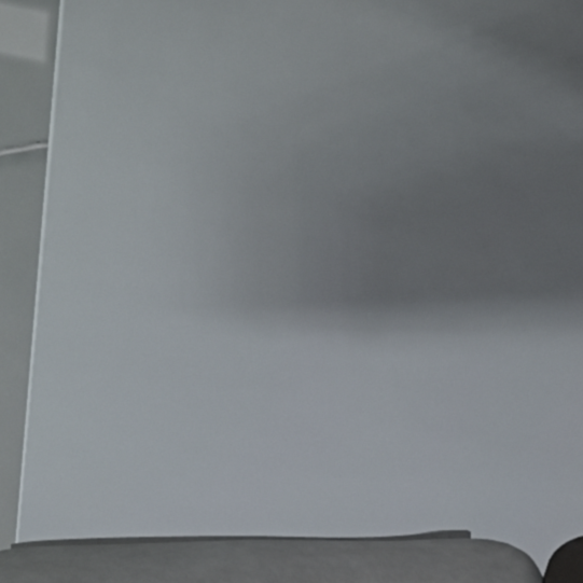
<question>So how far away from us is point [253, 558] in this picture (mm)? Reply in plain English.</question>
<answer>The scene depth at point [253, 558] is 99 mm.</answer>
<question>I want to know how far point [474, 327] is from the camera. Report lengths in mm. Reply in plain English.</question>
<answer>The distance from the camera to point [474, 327] is 183 mm.</answer>
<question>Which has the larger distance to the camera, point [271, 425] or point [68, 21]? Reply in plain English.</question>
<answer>In this photo, of point [271, 425] and point [68, 21], the more distant one is point [271, 425].</answer>
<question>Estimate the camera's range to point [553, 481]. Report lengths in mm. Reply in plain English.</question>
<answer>The camera sees point [553, 481] at a depth of 209 mm.</answer>
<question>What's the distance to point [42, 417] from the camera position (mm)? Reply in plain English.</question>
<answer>Point [42, 417] sits 186 mm from the camera.</answer>
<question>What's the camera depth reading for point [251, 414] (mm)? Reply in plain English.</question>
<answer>Point [251, 414] appears at a camera distance of 191 mm.</answer>
